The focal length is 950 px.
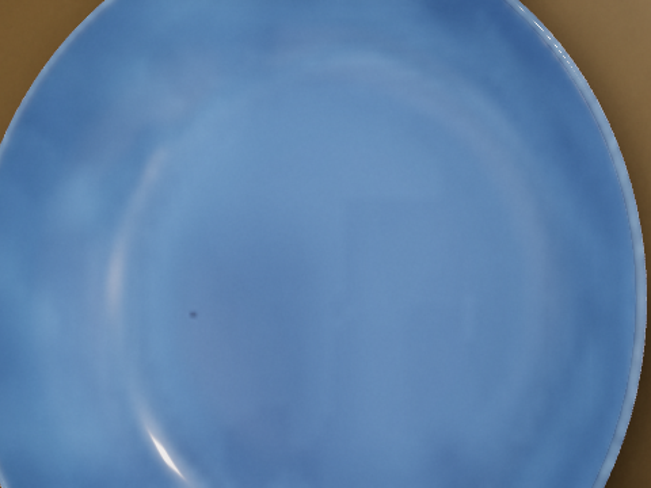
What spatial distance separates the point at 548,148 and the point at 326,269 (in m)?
0.052

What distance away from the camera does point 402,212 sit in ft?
0.616

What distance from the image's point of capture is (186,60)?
0.658 feet

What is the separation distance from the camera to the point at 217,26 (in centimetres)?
19.5

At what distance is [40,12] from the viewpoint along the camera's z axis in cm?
23.7

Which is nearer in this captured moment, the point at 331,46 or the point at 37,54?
the point at 331,46

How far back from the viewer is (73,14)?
9.13 inches

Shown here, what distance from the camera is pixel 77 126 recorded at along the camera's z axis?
0.202 meters

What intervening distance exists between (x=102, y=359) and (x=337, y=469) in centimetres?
5.8

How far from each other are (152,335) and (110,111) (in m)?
0.049

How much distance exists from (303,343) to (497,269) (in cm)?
4.3

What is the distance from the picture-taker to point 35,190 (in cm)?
20.3

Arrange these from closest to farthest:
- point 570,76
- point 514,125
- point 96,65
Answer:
point 570,76, point 514,125, point 96,65

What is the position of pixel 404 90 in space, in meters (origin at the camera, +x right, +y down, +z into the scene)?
(0.016, -0.031, 0.188)

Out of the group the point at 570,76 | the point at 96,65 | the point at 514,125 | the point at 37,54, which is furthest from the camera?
the point at 37,54

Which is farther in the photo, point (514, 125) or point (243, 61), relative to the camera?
point (243, 61)

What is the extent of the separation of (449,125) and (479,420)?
57 millimetres

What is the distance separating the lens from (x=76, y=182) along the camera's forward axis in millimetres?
207

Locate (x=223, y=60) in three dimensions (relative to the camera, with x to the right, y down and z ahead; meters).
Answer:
(-0.022, -0.039, 0.201)

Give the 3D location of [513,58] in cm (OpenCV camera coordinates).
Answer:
(3.3, -3.2, 16.5)

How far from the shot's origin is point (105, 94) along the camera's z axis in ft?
0.660

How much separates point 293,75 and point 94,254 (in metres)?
0.059

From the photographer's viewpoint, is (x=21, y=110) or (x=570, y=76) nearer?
(x=570, y=76)
